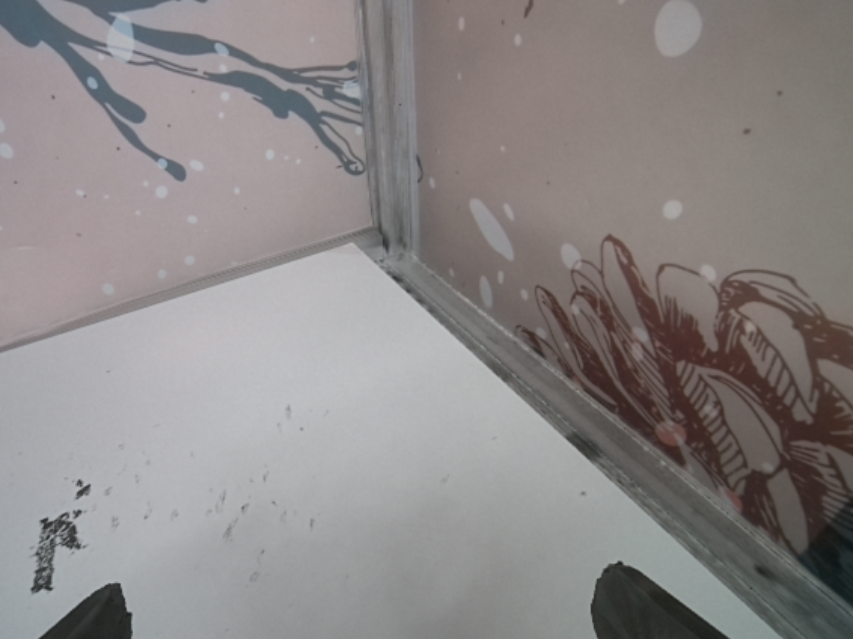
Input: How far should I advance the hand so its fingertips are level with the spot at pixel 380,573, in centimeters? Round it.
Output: Approximately 11 centimeters.
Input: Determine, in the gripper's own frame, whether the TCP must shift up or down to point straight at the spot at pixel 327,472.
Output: Down.
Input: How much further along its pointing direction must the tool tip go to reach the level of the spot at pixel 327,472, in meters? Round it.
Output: Approximately 0.17 meters.
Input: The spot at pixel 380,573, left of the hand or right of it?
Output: Right.
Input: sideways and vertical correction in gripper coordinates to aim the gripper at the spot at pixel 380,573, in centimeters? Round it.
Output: 1 centimeter to the right, 12 centimeters down.
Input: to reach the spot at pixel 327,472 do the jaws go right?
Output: No.
